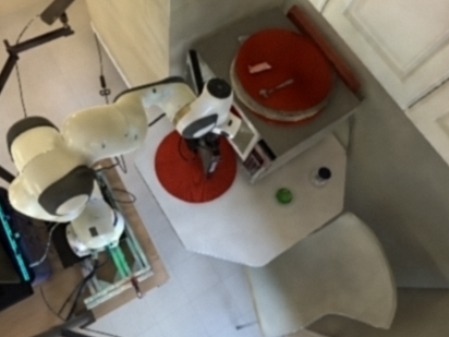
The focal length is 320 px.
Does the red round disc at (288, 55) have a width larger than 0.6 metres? No
